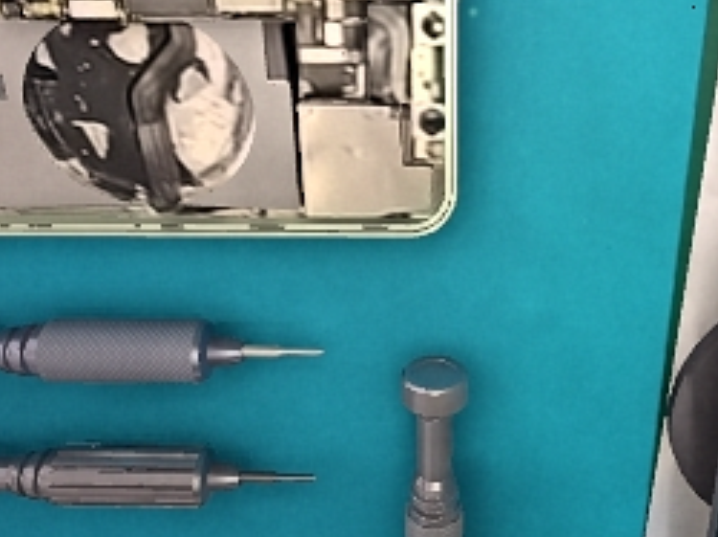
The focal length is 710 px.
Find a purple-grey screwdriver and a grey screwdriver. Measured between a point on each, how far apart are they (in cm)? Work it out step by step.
Purple-grey screwdriver: at (124, 346), depth ≈ 17.3 cm
Grey screwdriver: at (107, 466), depth ≈ 18.8 cm
Offset across the image ≈ 3.6 cm
Depth offset = 18.8 - 17.3 = 1.5 cm
Straight-line distance = sqrt(offset across the image^2 + depth offset^2) = sqrt(3.6^2 + 1.5^2) = 3.9 cm
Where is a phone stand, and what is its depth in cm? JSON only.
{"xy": [713, 366], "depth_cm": 18.4}
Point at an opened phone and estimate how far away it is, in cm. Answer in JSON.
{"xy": [294, 67], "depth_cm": 16.2}
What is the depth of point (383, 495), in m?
0.21
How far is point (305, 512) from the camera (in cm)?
20.8
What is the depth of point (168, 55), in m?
0.16
